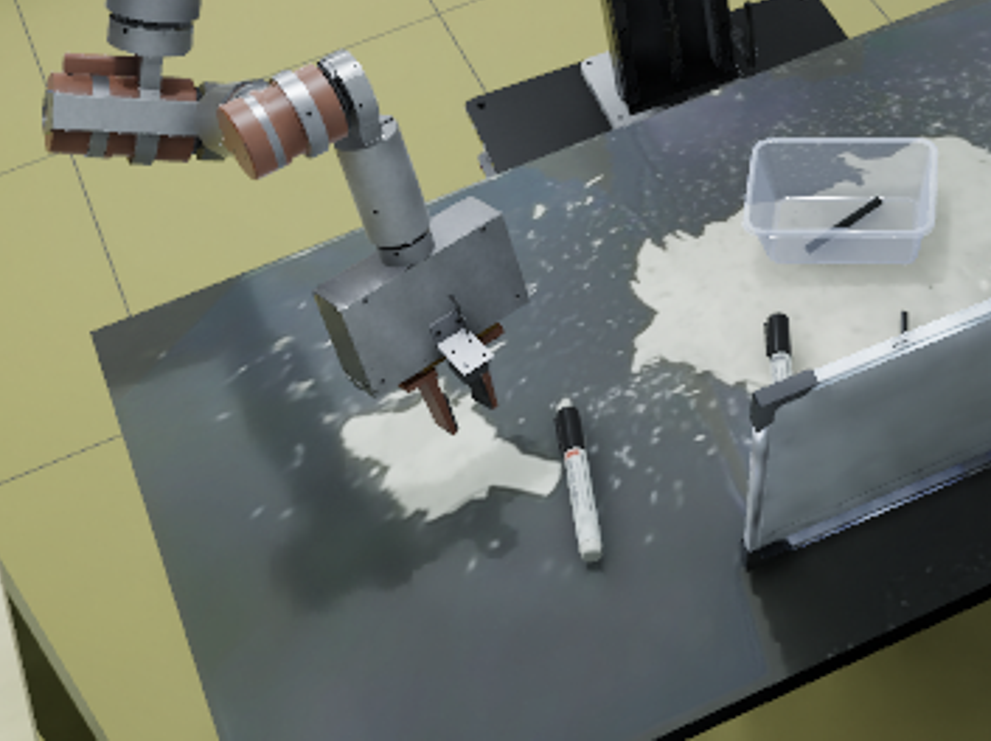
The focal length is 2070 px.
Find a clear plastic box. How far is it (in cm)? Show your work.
Location: (818, 192)
Edge pixels: (747, 200), (934, 200)
Size in pixels = 934 - 747 = 187 px
True size ≈ 16.1 cm
Depth = focal length * true size / size in pixels = 2070 * 16.1 / 187 = 178.2 cm
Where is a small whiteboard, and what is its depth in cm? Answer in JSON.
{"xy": [947, 374], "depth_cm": 144.3}
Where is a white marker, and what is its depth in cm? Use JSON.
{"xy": [585, 498], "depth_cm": 162.5}
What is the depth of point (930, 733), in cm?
231.6
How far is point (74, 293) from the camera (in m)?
2.93
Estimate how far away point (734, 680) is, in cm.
151.8
